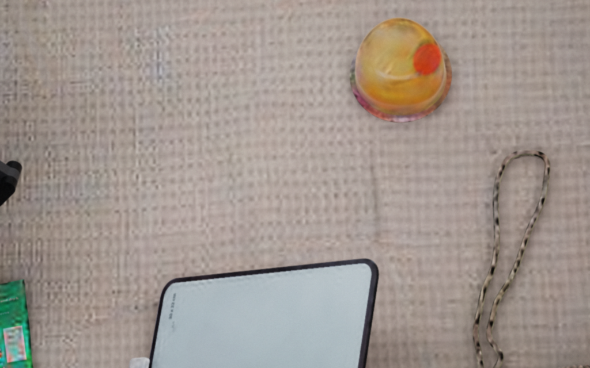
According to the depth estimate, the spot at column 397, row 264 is 1.83 meters from the camera.
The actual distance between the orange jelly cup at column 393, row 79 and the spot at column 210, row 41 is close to 0.17 meters.
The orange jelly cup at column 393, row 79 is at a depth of 1.83 meters.
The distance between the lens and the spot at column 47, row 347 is 1.83 meters.
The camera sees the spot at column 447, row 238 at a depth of 1.84 meters.
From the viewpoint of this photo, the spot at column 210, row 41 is 1.90 meters away.
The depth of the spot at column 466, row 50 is 1.89 meters.
